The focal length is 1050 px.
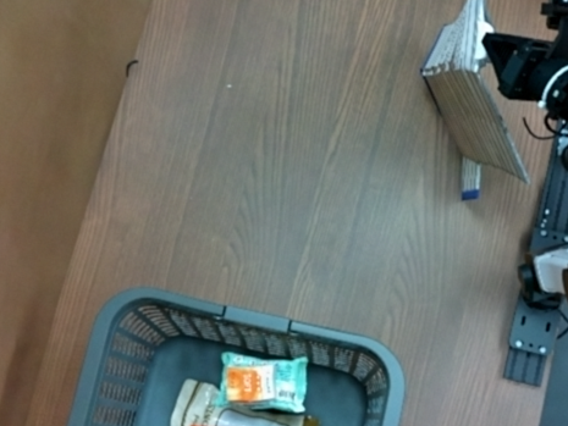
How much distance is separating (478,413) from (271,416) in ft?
1.079

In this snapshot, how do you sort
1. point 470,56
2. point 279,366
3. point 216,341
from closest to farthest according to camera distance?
point 470,56 → point 279,366 → point 216,341

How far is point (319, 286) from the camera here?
1722 mm

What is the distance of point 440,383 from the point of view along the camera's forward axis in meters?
1.675

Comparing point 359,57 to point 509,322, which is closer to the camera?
point 509,322

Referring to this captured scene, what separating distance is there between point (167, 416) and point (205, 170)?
1.354ft

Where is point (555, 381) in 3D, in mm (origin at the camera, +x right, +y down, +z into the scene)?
(622, 387, 2384)

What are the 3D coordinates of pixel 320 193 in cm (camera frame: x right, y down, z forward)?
(6.1, -3.3, 175.6)

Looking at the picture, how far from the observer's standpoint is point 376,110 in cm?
178.1

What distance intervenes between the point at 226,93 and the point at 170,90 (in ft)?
0.318

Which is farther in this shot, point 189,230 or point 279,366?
point 189,230

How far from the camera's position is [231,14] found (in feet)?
6.024

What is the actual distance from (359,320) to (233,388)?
27.3 centimetres

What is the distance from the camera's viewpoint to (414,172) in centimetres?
175.3

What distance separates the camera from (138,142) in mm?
1797

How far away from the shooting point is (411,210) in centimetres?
173.9

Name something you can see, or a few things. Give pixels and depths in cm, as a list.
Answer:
- teal packet (285, 387): 155.6 cm
- grey plastic basket (194, 355): 168.5 cm

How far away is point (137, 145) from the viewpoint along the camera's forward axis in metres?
1.795
